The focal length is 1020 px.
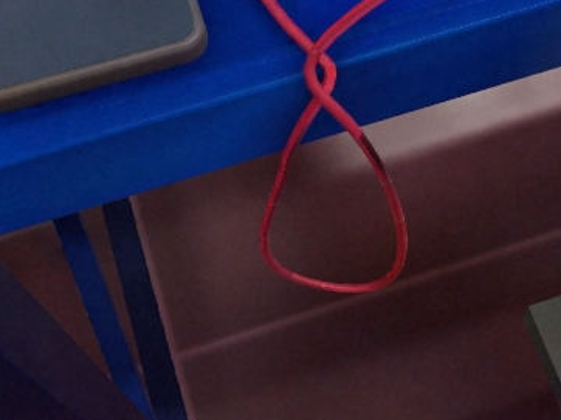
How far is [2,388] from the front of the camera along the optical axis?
0.37m

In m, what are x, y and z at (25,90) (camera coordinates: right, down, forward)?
(-0.080, -0.038, 0.327)

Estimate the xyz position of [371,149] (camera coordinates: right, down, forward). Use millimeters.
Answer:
(31, -21, 348)

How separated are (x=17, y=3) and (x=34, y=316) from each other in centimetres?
13.0

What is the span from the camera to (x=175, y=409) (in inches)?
37.54

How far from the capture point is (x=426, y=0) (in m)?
0.34

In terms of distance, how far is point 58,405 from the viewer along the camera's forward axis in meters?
0.41

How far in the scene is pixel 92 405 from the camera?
0.47 metres

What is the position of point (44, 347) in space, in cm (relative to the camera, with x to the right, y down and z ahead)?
(-9.2, 5.4, 40.8)

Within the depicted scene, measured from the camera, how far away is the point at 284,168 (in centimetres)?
37.4

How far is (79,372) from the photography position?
1.530ft

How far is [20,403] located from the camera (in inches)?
15.43

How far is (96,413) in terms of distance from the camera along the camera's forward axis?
478mm
